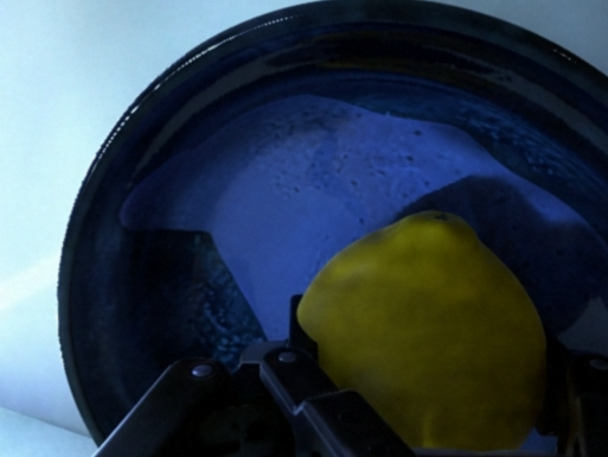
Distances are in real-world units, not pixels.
How far is pixel (190, 382) to pixel (587, 366)? -> Around 8.6 cm
Find the real distance, not the image one, between pixel (413, 192) and pixel (187, 58). -> Around 8.4 cm
what's the real distance pixel (135, 221) to pixel (454, 411) -> Around 10.4 cm
Of pixel (413, 192) and pixel (587, 366), which one is farther from the camera? -> Pixel (413, 192)
pixel (454, 411) further than 17 cm from cam
Return a boolean. -> False
please estimate depth for pixel (187, 58) -> Around 12.2 cm
